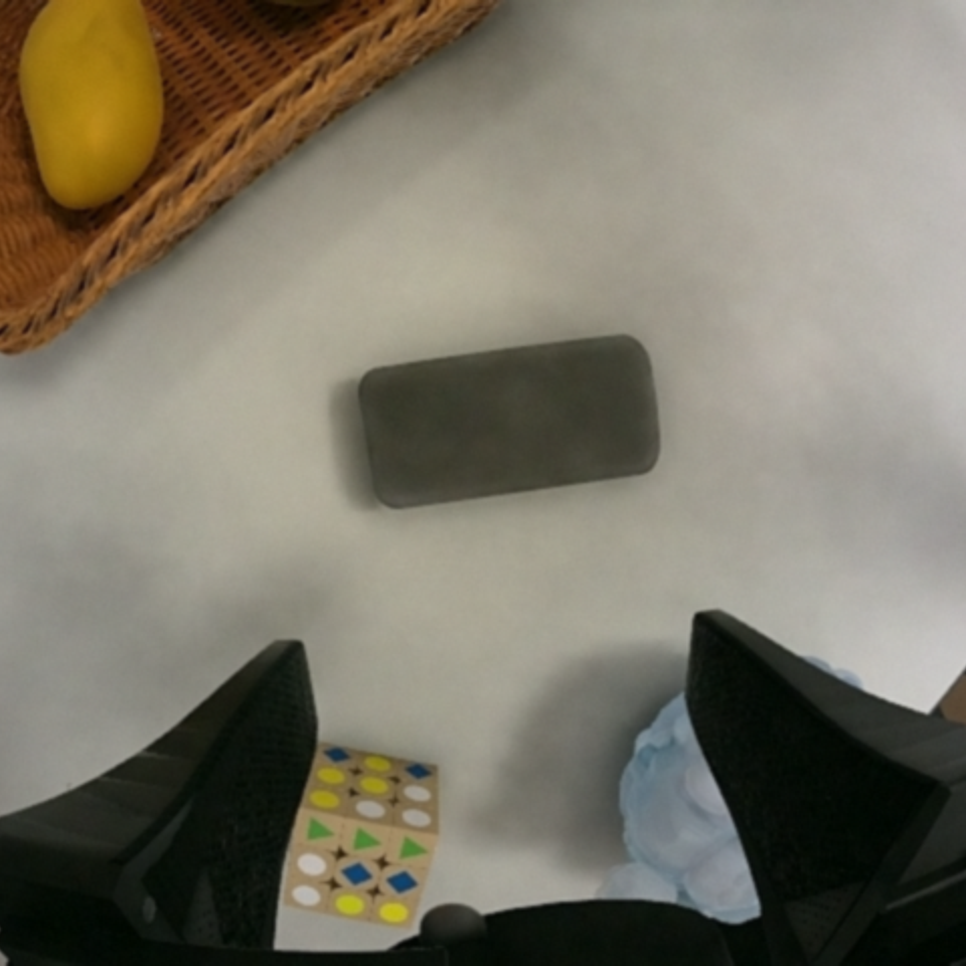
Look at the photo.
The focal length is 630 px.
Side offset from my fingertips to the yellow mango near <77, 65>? 147 mm to the left.
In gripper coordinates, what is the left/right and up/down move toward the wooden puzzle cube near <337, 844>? 53 mm to the left / 129 mm down.
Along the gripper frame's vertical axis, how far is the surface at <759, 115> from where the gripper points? 164 mm up.
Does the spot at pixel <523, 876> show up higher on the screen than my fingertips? Nope.
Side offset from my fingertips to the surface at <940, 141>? 284 mm to the right.
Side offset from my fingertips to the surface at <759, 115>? 148 mm to the right.
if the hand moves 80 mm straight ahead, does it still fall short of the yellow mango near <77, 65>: Yep.
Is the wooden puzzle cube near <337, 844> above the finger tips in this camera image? Nope.
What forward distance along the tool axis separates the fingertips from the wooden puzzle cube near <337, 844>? Approx. 57 mm.
